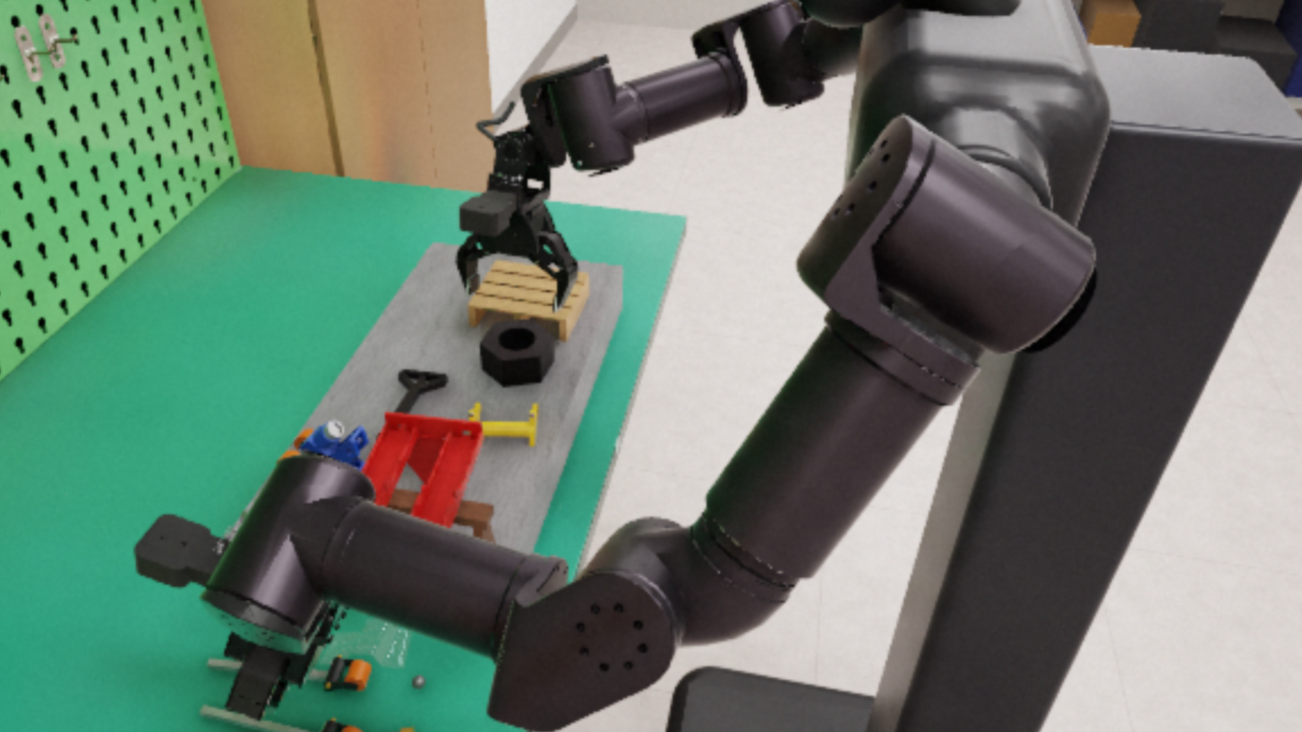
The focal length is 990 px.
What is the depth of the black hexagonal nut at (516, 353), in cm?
128.4
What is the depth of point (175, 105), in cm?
171.4
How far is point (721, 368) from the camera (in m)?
2.774
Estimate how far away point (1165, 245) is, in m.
0.707
